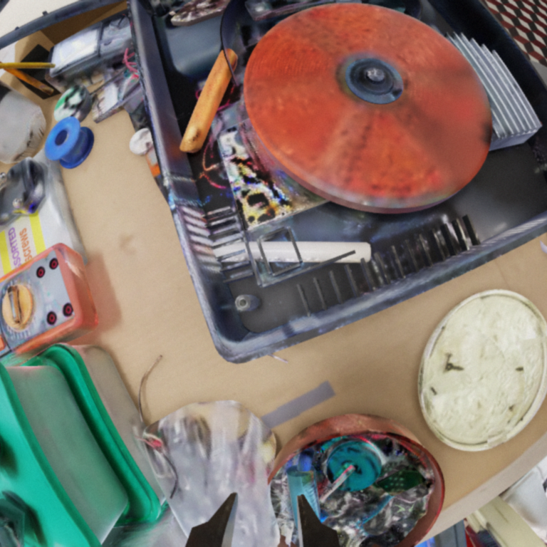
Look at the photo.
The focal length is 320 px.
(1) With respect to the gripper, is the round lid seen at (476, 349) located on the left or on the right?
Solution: right
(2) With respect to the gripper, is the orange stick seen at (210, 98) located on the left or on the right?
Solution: left
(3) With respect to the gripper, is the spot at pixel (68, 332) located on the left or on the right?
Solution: left
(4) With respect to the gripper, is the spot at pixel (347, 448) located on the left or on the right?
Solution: right
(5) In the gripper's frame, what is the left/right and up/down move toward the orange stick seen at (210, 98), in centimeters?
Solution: left: 4.4, then up: 22.9
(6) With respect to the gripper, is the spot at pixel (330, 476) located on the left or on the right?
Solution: right
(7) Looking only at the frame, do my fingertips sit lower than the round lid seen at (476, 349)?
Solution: yes
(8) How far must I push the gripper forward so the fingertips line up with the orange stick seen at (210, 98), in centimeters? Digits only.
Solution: 7.5
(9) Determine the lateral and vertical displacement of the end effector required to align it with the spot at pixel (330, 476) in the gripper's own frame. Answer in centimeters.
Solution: right: 4.3, then down: 4.8
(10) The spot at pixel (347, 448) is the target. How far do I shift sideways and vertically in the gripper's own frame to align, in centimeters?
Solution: right: 5.5, then down: 2.3
